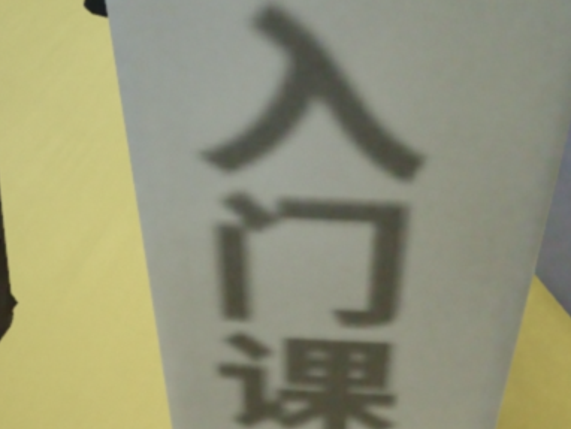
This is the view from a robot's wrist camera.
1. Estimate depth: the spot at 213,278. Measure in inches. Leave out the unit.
3.1
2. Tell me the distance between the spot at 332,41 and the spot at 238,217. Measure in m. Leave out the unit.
0.019
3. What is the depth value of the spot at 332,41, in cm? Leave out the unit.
6.1
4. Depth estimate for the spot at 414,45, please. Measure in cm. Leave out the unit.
6.1
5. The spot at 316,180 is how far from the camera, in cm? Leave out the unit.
7.0
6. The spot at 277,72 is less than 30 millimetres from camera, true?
no
